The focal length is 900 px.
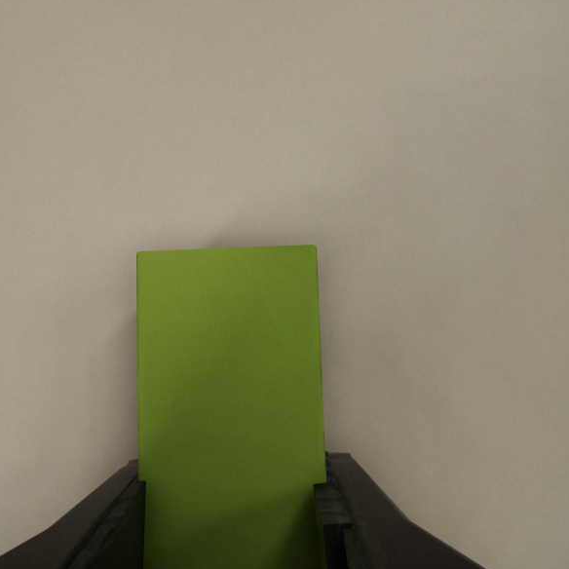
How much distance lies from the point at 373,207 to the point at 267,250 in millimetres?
39

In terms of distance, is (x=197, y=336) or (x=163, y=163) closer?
(x=197, y=336)

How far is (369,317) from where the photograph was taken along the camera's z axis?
0.163 meters

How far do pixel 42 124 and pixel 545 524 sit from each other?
0.116m

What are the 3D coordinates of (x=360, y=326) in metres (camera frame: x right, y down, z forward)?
(0.014, 0.008, 0.163)

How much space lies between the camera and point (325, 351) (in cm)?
16.2

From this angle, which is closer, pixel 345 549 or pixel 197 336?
pixel 345 549

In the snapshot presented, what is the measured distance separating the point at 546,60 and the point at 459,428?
0.069 metres

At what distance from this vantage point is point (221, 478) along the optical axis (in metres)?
0.127

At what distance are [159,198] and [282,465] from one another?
0.199 ft

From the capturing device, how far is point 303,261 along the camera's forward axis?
0.131 meters

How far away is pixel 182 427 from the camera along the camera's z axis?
0.128m

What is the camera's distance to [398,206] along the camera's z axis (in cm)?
16.4

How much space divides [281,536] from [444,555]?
0.120 ft

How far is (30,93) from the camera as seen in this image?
16.7cm

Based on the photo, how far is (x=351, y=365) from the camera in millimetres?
162

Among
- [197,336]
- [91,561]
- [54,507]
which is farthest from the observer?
[54,507]

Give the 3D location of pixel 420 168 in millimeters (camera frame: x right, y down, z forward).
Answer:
(25, -21, 165)

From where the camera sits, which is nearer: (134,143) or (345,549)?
(345,549)

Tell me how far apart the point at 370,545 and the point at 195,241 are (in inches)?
3.12

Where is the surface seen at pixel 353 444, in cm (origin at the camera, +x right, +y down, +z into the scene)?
(1.2, 2.9, 16.1)

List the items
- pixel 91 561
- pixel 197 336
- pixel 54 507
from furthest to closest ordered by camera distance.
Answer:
1. pixel 54 507
2. pixel 197 336
3. pixel 91 561

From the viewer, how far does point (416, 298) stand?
0.163m
